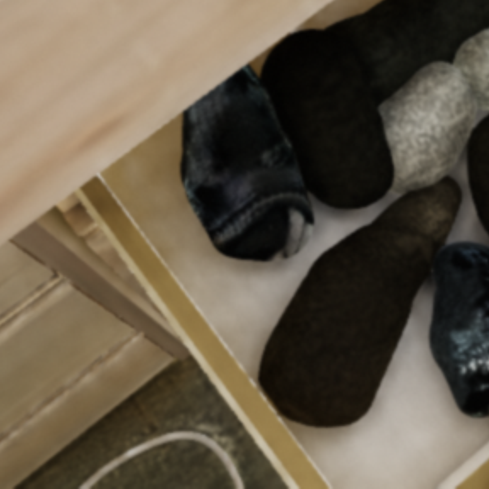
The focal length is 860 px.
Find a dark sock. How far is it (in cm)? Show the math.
Position in the image: (240, 204)
Edge pixels: (185, 188), (293, 152)
Size in the image = sqrt((293 - 185)^2 + (188 - 152)^2) = 114 px
True size ≈ 7.0 cm
Depth = focal length * true size / size in the image = 860 * 7.0 / 114 = 52.8 cm
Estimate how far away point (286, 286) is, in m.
0.568
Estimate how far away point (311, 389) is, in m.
0.492
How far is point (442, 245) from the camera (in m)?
0.562
